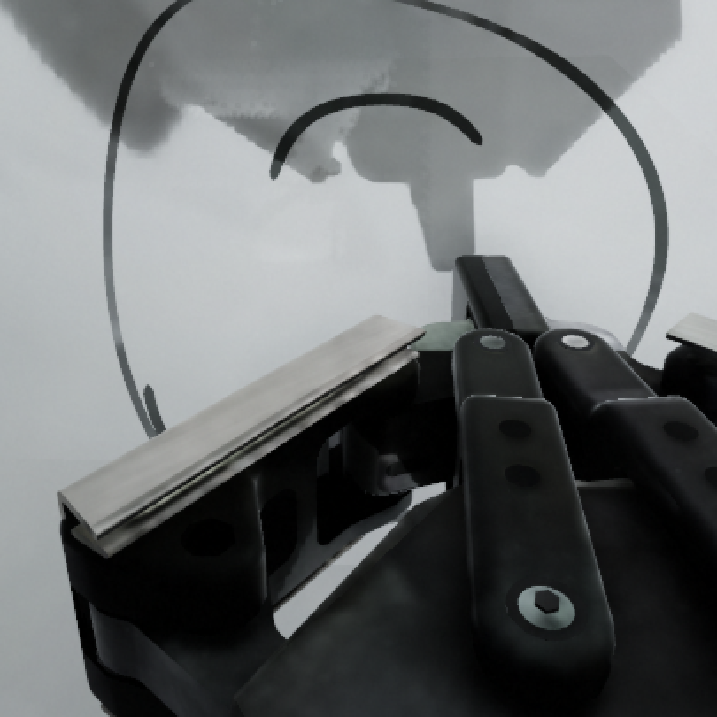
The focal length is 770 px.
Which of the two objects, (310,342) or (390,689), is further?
(310,342)

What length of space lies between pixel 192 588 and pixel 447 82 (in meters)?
0.14

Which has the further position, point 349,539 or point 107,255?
point 107,255

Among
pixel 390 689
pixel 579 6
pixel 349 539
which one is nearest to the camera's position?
pixel 390 689

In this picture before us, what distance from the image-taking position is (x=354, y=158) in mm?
186

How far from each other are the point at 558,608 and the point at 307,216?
13.0cm

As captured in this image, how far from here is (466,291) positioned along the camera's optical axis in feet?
0.50

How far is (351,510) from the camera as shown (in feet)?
0.41

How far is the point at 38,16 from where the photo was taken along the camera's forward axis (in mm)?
180

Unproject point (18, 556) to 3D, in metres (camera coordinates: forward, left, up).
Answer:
(0.190, 0.084, -0.048)

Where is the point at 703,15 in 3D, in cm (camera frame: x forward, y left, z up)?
(18.6, -8.3, 8.3)

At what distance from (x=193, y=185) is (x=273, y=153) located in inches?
0.83

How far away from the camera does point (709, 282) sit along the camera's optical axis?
7.52 inches

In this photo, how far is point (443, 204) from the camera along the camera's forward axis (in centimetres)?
18.7

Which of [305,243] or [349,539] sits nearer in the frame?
[349,539]

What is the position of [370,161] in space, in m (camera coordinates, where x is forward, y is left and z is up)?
(0.186, -0.003, 0.048)

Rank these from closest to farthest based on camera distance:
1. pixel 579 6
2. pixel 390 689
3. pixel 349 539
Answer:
pixel 390 689 → pixel 349 539 → pixel 579 6

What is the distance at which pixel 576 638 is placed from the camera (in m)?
0.07

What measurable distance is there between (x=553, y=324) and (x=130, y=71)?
119 mm

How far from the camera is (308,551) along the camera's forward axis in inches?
4.52

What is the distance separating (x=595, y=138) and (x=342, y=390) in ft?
0.37

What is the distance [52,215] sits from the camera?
0.604 feet
